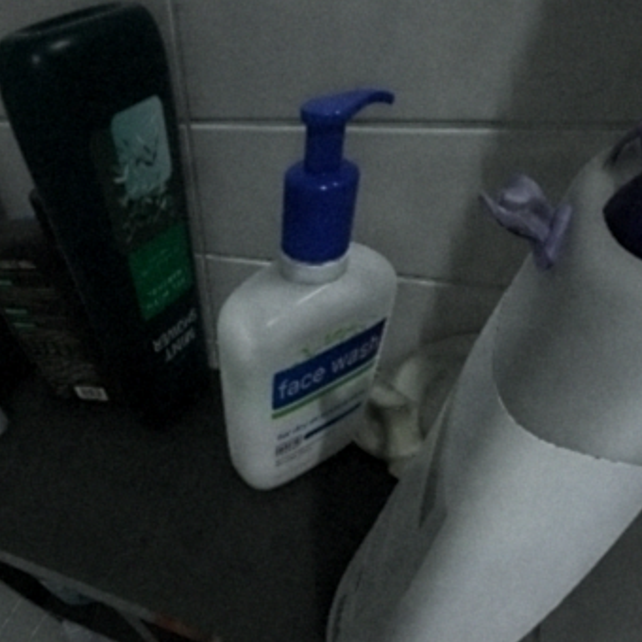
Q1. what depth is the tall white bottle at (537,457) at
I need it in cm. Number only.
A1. 7.9

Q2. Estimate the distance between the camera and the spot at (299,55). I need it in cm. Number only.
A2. 24.6

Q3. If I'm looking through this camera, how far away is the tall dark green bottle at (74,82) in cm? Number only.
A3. 18.4

